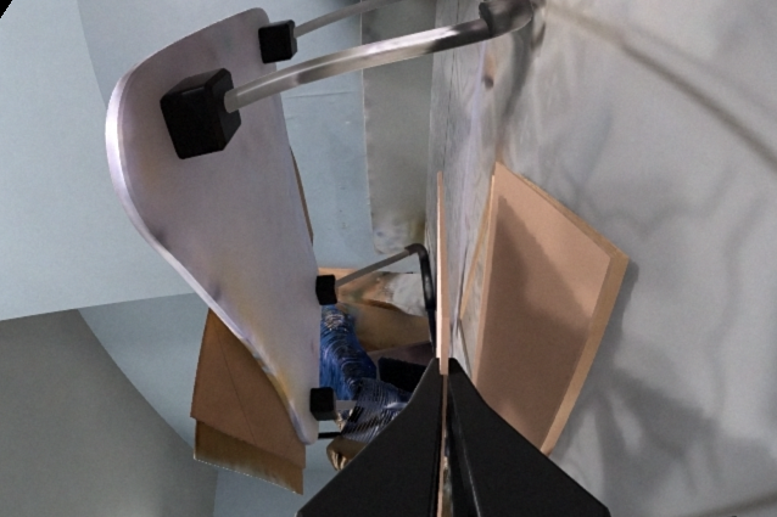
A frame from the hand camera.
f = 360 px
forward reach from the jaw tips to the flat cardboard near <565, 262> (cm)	5
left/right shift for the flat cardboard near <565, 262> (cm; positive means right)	5
